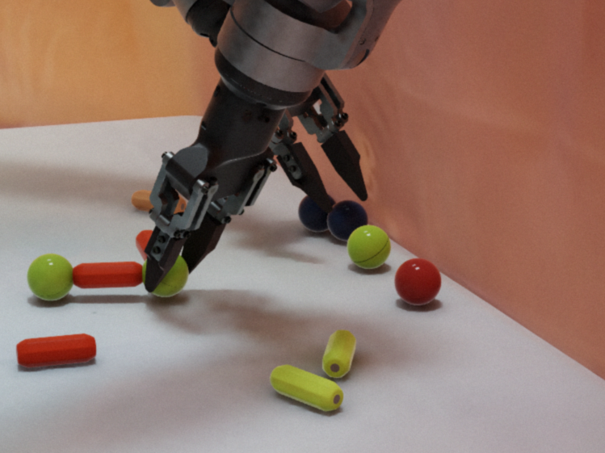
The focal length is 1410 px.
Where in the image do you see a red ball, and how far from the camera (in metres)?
(409,287), 1.021 metres

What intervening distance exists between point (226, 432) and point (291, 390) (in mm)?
58

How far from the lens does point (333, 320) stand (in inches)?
39.59

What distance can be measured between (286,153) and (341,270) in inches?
4.03

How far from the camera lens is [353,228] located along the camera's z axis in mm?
1167

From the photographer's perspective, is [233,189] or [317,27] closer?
[317,27]

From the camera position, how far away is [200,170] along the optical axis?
3.097 feet

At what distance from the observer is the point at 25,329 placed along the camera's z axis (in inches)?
38.64

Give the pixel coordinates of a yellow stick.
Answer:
[324, 398]

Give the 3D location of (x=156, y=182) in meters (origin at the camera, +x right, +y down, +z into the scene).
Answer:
(-0.100, -0.030, 0.969)

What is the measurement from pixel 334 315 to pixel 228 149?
152mm

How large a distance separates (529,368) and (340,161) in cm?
29.0

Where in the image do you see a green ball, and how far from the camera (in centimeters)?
[367, 240], 109.8 centimeters

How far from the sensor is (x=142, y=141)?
4.956ft

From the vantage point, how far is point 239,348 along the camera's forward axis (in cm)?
95.4

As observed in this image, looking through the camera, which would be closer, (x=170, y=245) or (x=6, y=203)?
(x=170, y=245)

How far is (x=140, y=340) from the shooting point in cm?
96.5

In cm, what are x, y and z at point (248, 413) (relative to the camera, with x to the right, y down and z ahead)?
(-3.3, 11.3, 85.5)

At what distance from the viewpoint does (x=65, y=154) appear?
4.767 ft

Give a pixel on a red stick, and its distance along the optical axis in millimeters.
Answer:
(106, 275), 1028 millimeters

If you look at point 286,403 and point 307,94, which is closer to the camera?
point 286,403
